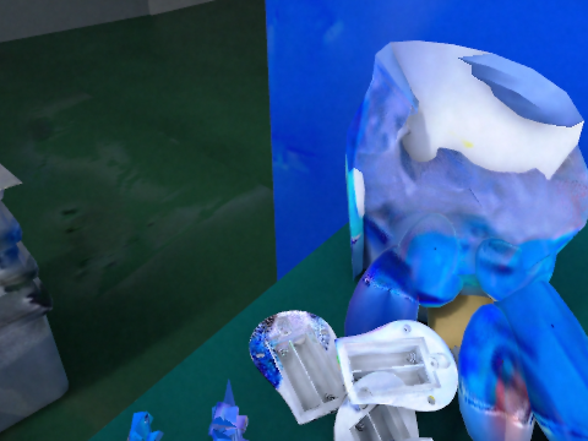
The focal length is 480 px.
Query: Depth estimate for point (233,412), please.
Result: 214 mm
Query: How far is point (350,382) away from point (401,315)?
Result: 82 mm
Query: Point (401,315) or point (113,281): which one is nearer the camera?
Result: point (401,315)
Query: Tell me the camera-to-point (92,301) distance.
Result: 1392 mm
